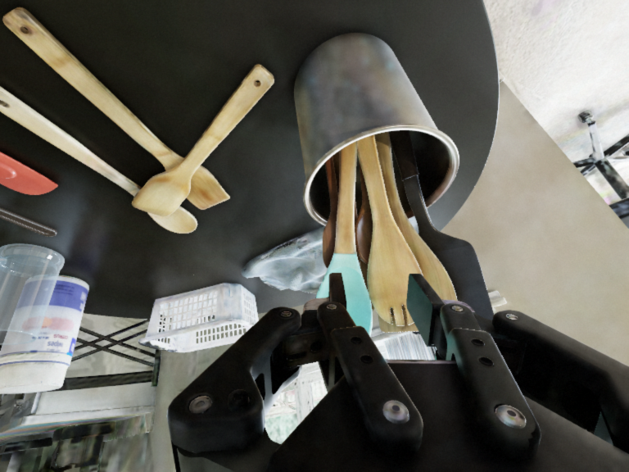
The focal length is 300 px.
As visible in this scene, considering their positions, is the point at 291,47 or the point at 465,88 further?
the point at 465,88

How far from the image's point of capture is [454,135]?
451mm

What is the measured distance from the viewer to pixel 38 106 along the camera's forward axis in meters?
0.324

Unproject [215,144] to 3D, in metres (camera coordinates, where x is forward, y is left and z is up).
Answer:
(0.385, 0.129, 0.119)

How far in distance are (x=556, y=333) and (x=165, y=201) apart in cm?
48.1

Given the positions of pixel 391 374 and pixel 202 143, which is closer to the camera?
pixel 391 374

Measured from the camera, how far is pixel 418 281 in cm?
15.1

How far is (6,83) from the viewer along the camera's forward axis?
0.983 ft

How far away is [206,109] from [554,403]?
15.42 inches

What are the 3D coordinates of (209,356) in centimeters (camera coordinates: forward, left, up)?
(176.7, 63.0, -72.3)

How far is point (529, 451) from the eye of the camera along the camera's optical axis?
61 millimetres

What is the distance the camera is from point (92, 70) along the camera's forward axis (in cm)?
30.1

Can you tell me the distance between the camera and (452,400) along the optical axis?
7.9cm

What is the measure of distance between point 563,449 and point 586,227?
3.502 ft

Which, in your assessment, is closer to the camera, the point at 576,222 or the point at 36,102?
the point at 36,102

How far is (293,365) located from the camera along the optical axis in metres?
0.117

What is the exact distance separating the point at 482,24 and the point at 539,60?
4.065ft
